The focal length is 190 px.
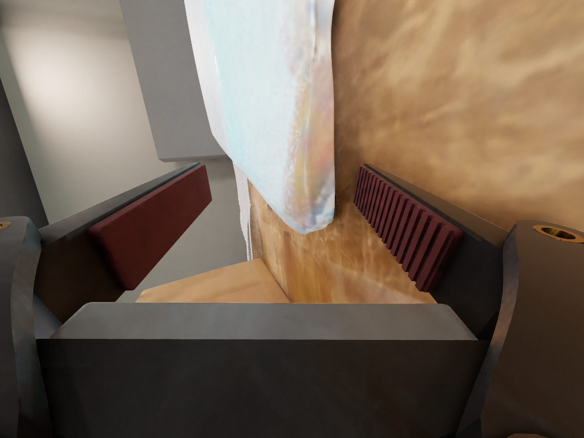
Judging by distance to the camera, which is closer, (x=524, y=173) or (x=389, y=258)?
(x=524, y=173)

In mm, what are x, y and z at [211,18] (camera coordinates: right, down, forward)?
(-50, -122, 123)

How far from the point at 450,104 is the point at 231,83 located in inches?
4.94

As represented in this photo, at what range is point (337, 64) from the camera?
0.14 meters

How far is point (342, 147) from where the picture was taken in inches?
5.80

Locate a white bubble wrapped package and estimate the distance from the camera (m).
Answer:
[262,107], 0.123 m

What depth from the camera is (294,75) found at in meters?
0.11

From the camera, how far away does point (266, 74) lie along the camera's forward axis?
116 mm

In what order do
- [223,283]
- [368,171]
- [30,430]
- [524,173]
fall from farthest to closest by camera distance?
[223,283] > [368,171] > [524,173] > [30,430]

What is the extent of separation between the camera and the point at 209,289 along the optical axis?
41.8 centimetres

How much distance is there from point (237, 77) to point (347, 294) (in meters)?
0.19

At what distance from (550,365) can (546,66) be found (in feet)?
0.28

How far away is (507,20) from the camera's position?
65 millimetres

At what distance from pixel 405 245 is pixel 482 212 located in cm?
3.9

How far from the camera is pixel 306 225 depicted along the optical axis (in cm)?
11.7

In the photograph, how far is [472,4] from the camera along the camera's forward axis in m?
0.07

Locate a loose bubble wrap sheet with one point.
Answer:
(244, 187)

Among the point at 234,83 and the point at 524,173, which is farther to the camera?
the point at 234,83

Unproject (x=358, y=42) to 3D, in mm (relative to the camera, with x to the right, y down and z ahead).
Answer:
(39, -103, 119)
